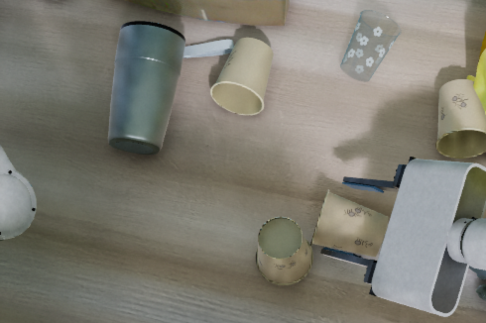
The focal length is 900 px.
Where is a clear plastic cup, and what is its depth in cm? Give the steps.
Pixel: (367, 33)
Endpoints: (346, 74), (385, 15)
Size in pixels = sqrt((385 - 346)^2 + (74 - 15)^2) = 71 px
Actual size ≈ 9.4 cm
Depth = focal length * actual size / size in pixels = 900 * 9.4 / 71 = 119.2 cm
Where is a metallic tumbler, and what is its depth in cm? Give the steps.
Pixel: (135, 88)
Endpoints: (153, 154), (178, 30)
Size in pixels = sqrt((178 - 153)^2 + (154 - 30)^2) = 126 px
Actual size ≈ 16.5 cm
Depth = focal length * actual size / size in pixels = 900 * 16.5 / 126 = 117.9 cm
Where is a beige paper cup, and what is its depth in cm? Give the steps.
Pixel: (353, 220)
Endpoints: (318, 217), (382, 237)
Size in pixels = sqrt((382 - 318)^2 + (237 - 217)^2) = 67 px
Actual size ≈ 8.2 cm
Depth = focal length * actual size / size in pixels = 900 * 8.2 / 67 = 110.1 cm
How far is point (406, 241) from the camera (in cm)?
96.3
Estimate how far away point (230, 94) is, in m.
1.22
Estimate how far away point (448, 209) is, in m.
0.93
